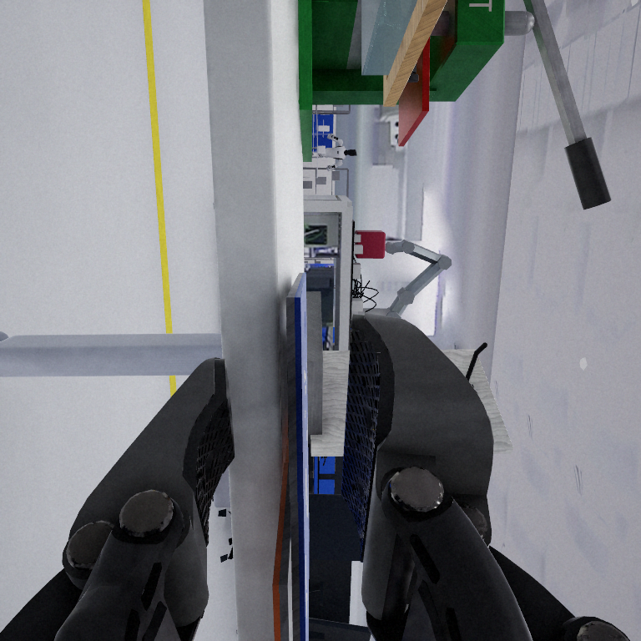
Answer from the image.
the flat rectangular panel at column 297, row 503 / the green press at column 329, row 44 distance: 48.1 centimeters.
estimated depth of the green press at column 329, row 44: 49.1 centimeters.
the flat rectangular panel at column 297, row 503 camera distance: 13.0 centimeters.
